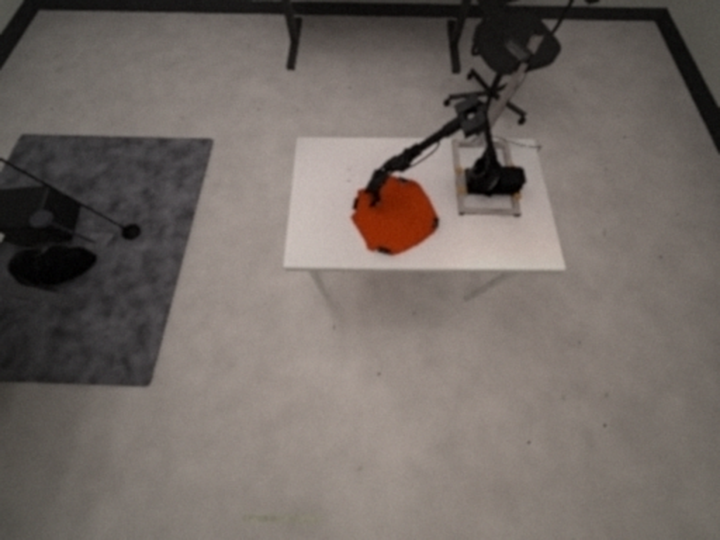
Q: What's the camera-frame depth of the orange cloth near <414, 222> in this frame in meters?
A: 1.00 m
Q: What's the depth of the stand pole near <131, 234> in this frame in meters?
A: 1.77 m
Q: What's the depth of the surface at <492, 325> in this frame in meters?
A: 1.60 m
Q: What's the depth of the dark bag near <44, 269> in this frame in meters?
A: 1.54 m
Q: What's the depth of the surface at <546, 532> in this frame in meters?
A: 1.29 m
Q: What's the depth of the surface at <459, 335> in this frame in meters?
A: 1.58 m
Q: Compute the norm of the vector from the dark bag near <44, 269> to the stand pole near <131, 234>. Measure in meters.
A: 0.45 m
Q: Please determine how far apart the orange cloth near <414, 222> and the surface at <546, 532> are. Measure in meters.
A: 1.62 m
